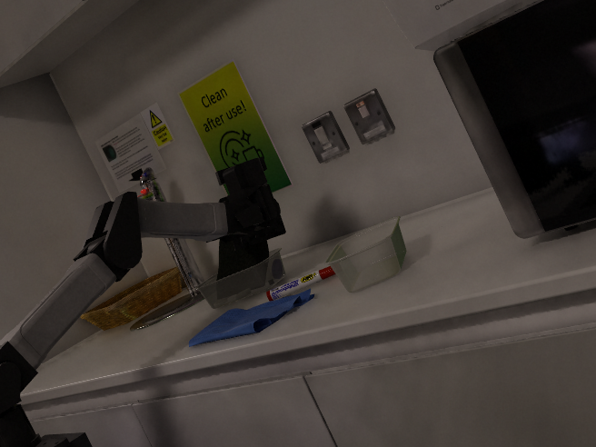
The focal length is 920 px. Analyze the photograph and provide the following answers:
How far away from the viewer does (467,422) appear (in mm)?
1097

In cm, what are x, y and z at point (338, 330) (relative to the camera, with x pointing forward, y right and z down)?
(117.8, 5.1, 13.6)

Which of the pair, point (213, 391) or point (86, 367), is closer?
point (213, 391)

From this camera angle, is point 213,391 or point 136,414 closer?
point 213,391

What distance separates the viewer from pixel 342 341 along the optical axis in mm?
1213

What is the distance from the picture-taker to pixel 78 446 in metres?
1.229

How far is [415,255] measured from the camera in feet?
4.533

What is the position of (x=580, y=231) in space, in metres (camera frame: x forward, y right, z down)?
(1.078, 0.322, 0.009)

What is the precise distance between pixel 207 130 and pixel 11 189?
1.748 ft

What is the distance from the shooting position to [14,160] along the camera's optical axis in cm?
223.4

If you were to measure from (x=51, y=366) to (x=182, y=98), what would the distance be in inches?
26.67

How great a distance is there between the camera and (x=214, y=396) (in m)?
1.410

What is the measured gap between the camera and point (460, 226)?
1446 mm

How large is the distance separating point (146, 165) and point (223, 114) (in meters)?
0.332

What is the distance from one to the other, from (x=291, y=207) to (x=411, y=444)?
2.897 ft

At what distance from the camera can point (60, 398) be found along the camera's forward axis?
178.8 centimetres

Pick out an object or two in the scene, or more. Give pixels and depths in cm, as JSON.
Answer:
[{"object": "clear lunchbox", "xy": [372, 249], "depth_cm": 129.3}, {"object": "blue cloth", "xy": [225, 322], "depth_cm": 149.8}, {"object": "white marker", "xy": [290, 289], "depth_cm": 153.8}, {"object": "drawer", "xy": [440, 415], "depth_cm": 112.1}, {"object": "wicker basket", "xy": [124, 312], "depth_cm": 216.3}]

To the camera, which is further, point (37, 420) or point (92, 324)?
point (92, 324)
